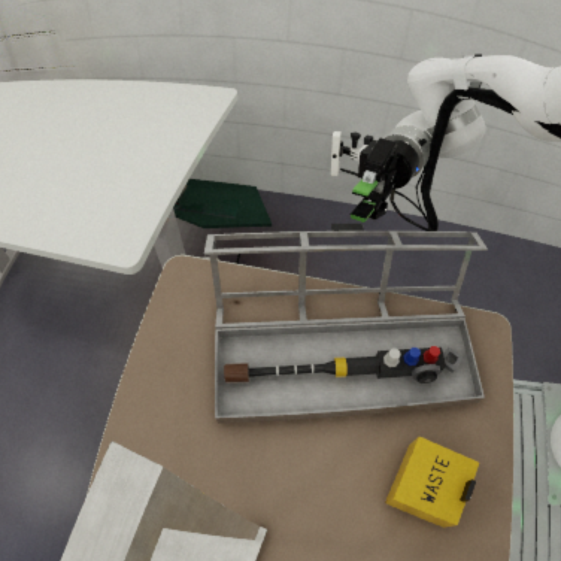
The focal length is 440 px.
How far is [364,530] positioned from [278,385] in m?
0.238

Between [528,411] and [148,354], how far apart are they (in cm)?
70.7

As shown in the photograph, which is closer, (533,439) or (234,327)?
(234,327)

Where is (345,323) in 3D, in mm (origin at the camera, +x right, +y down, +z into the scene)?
(97, 64, 658)

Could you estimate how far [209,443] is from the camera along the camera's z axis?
0.585 m

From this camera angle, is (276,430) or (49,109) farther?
(49,109)

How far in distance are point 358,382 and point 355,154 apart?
38.8 centimetres

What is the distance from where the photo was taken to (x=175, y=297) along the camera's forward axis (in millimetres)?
717

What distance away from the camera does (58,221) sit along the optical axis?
885mm

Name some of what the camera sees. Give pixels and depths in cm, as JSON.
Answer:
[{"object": "grey container", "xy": [369, 340], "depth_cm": 66.4}, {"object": "yellow box", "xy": [433, 473], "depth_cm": 50.3}, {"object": "desk", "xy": [5, 172], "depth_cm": 99.0}]

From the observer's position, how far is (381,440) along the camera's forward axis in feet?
1.910

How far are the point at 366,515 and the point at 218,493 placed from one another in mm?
201

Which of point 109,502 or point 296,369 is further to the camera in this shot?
point 296,369

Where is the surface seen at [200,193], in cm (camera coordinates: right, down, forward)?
(-38.3, -41.2, 206.4)

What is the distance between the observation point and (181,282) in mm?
733

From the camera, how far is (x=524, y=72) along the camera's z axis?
19.91 inches

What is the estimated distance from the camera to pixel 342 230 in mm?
609

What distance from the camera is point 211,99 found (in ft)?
3.666
